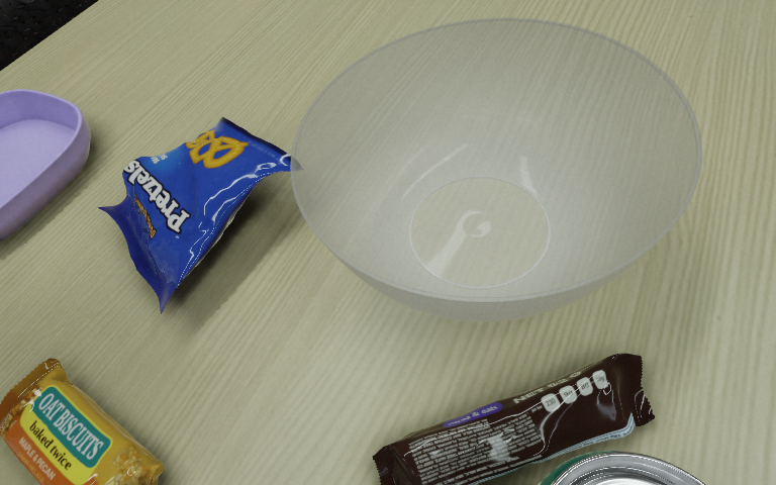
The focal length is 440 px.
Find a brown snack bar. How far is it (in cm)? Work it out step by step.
Pixel: (595, 393)
Endpoints: (503, 398), (527, 463)
Apparent span = sqrt((527 - 503)^2 + (463 - 398)^2) = 69 px
Real span ≈ 3.1 cm
Distance from the camera = focal length * real span / apparent span = 440 * 3.1 / 69 = 19.8 cm
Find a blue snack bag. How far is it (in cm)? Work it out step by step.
Pixel: (187, 195)
Endpoints: (130, 255), (243, 129)
Apparent span = sqrt((243 - 130)^2 + (255 - 129)^2) = 169 px
Real span ≈ 12.0 cm
Distance from the camera = focal length * real span / apparent span = 440 * 12.0 / 169 = 31.2 cm
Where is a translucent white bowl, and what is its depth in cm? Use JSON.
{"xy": [541, 209], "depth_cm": 29.4}
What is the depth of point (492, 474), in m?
0.20
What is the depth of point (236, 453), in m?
0.24
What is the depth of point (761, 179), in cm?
28.1
